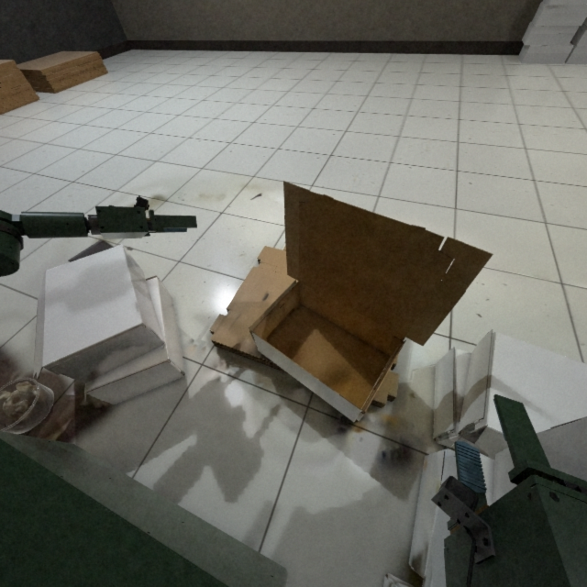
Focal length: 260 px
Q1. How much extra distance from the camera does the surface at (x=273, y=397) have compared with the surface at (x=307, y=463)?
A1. ~0.086 m.

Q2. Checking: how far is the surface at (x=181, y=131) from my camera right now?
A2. ~1.669 m.

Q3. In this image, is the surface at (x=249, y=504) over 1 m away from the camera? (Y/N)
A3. N.

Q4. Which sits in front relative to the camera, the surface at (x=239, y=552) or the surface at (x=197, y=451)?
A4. The surface at (x=239, y=552).

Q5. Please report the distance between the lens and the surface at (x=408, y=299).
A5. ~0.479 m.

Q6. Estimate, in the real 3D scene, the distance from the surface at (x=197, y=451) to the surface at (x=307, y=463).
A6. ~0.248 m.

